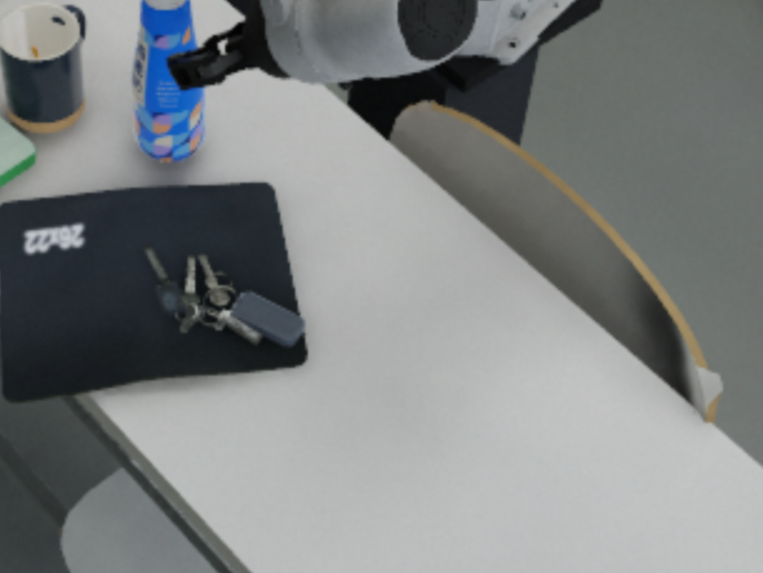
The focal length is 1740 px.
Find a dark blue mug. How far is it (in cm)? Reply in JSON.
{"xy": [43, 98], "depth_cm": 164.3}
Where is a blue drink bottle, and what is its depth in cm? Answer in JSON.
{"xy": [166, 133], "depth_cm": 163.1}
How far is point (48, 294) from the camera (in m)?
1.554
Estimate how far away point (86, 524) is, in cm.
181.6
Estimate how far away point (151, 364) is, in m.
1.504
